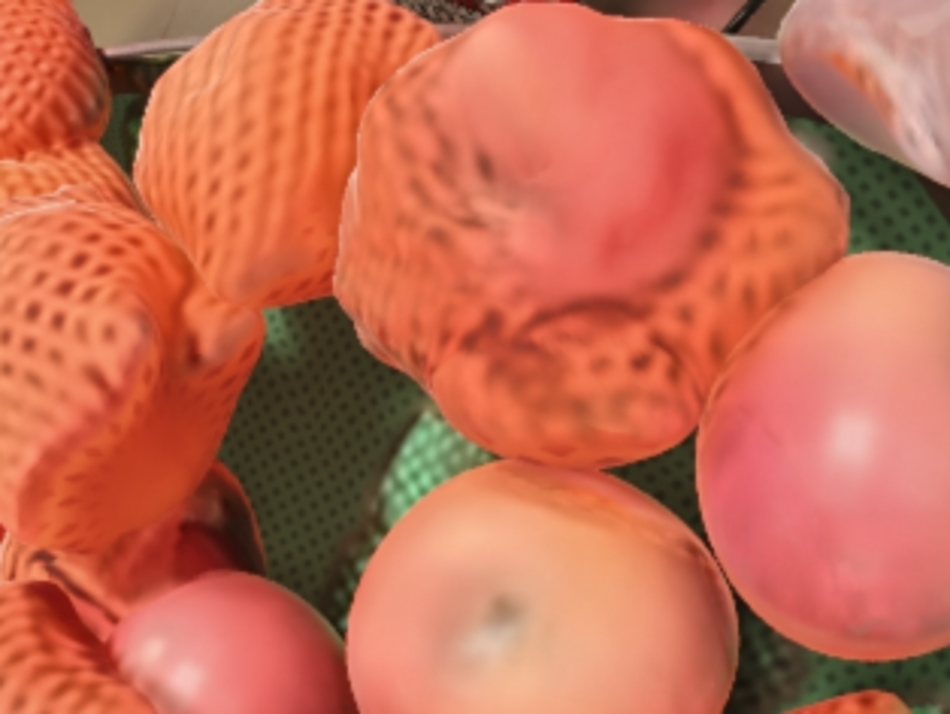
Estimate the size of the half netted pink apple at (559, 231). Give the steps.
Real size ≈ 9.5 cm
Opposite edges: (421, 386), (731, 42)
Size in the image = √((731 - 421)² + (386 - 42)²) = 463 px
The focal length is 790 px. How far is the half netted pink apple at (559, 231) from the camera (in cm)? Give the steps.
Depth = focal length · real size / size in the image = 790 · 9.5 / 463 = 16.2 cm
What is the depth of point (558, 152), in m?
0.156
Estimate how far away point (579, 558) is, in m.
0.143
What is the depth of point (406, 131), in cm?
15.1
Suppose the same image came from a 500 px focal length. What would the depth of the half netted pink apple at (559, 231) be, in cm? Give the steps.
Depth = focal length · real size / size in the image = 500 · 9.5 / 463 = 10.3 cm
